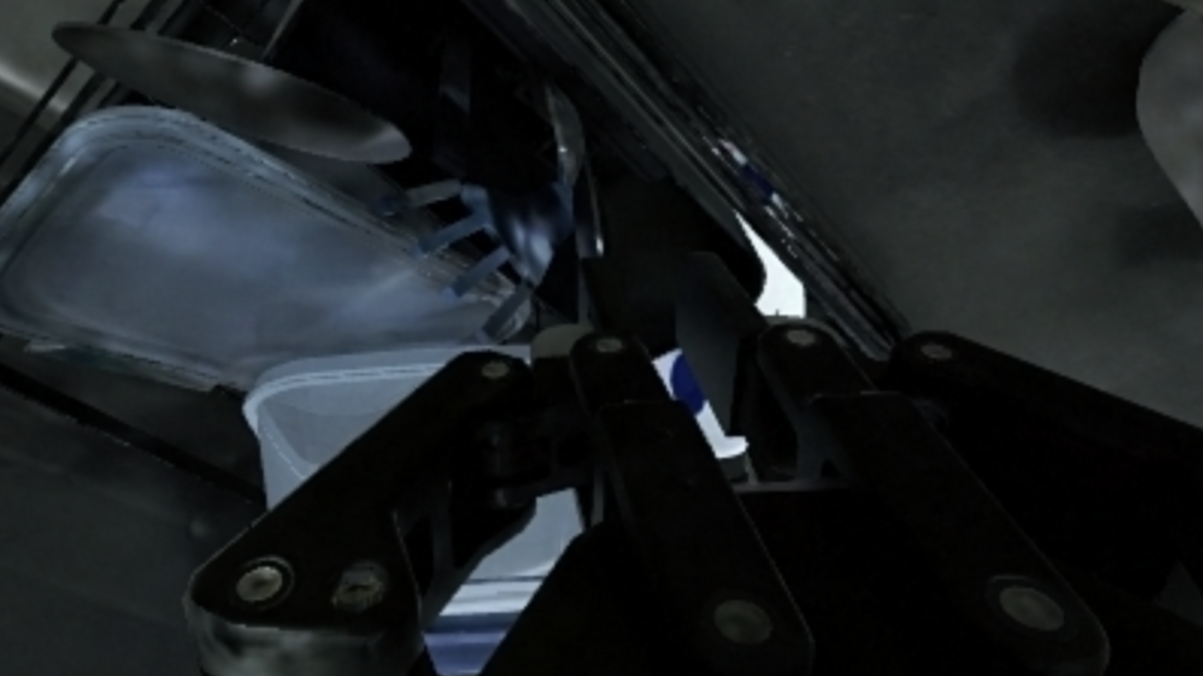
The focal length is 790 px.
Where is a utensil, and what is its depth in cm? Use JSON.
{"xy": [183, 65], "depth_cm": 13.7}
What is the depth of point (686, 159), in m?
0.235
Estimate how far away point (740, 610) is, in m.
0.070
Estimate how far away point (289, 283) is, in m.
0.305
